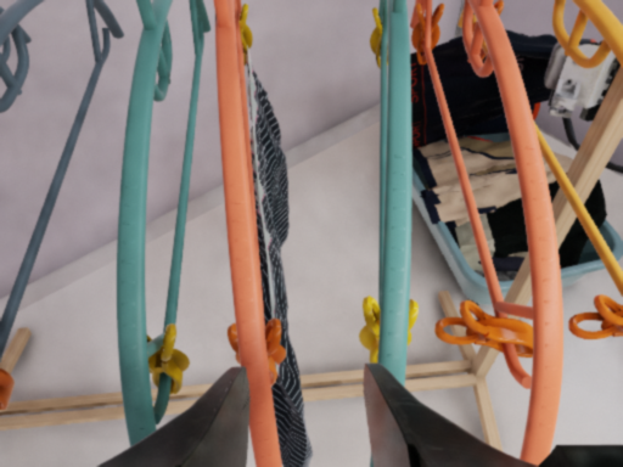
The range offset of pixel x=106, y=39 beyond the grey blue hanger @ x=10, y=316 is 0.169 meters.
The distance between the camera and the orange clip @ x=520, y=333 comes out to 0.218 meters.
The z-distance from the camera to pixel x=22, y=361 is 0.674 meters.
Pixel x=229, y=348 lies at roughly 0.678 meters from the camera.
